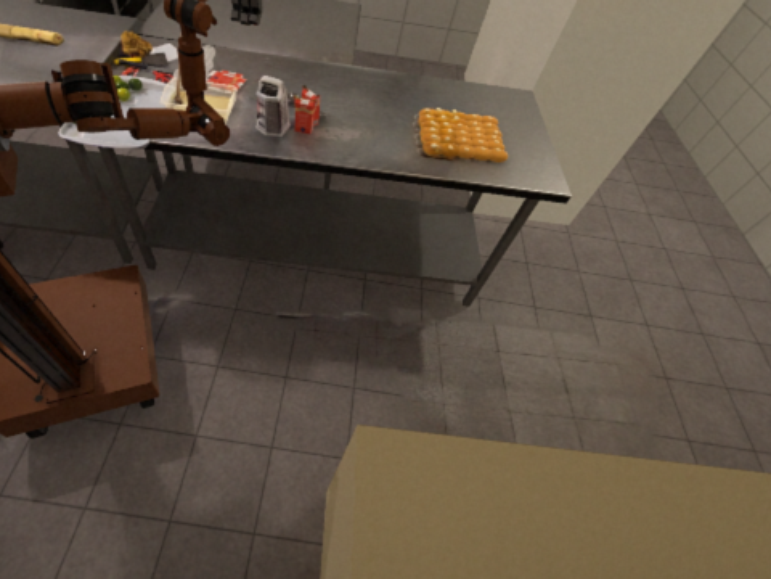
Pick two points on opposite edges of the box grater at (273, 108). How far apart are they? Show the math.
Physical size ~ 20.7 cm
Opposite edges: (272, 136), (275, 79)
Size in the image = sqrt((275 - 272)**2 + (136 - 79)**2) = 57 px
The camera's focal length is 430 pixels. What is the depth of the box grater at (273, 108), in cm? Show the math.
Distance = focal length * physical size / size in the image = 430 * 20.7 / 57 = 156.2 cm
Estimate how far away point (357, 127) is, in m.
1.775
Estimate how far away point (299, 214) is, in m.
2.446
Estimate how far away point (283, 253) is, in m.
2.269
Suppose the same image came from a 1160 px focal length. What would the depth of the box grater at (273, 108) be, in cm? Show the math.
Distance = focal length * physical size / size in the image = 1160 * 20.7 / 57 = 421.3 cm
